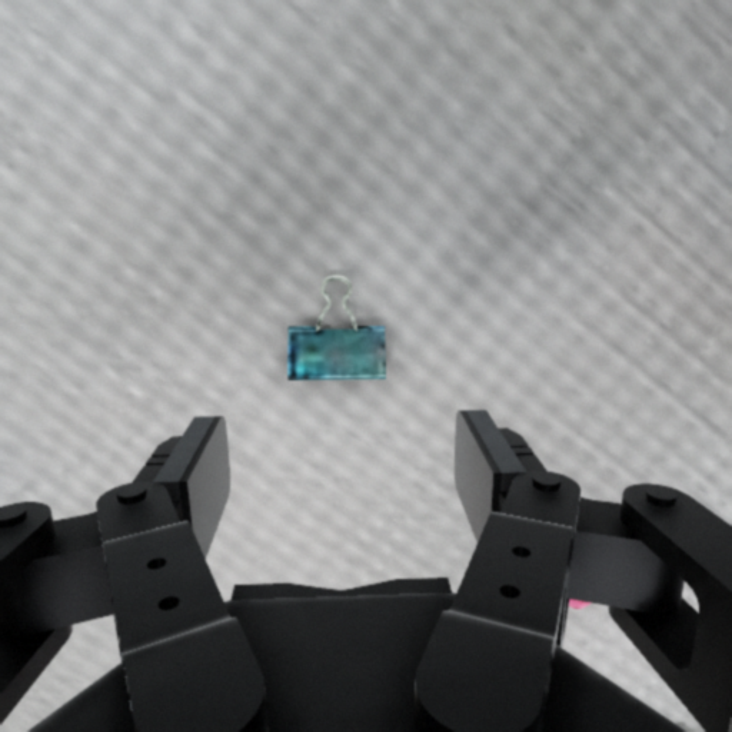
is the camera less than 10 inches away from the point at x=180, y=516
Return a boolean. True
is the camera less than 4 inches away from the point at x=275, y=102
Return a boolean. False
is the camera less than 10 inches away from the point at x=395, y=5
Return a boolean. True
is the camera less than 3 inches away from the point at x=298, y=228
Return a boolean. False
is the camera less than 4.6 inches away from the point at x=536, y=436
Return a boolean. False
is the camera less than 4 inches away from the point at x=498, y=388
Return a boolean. False
